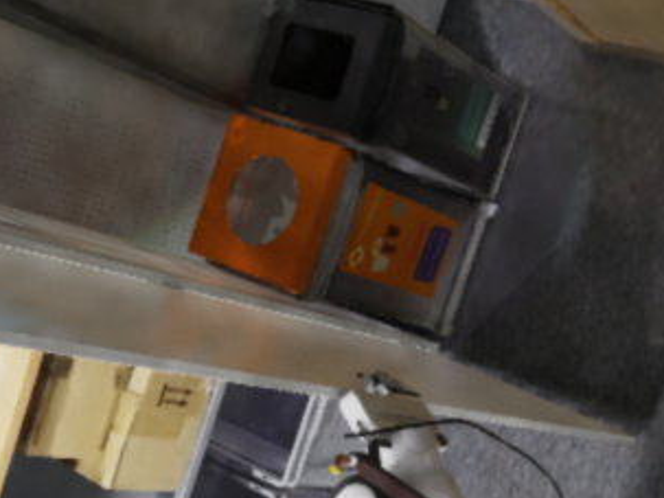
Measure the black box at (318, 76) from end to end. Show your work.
Actual size ≈ 27.1 cm
Endpoints: (302, 126), (341, 6)
Apparent size = √((341 − 302)² + (126 − 6)²) = 126 px
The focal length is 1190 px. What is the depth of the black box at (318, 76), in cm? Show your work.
Depth = focal length × actual size / apparent size = 1190 × 27.1 / 126 = 255.9 cm
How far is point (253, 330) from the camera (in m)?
2.111
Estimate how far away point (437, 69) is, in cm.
277.1
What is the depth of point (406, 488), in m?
1.563
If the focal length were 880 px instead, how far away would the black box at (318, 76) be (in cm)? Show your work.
Depth = focal length × actual size / apparent size = 880 × 27.1 / 126 = 189.3 cm
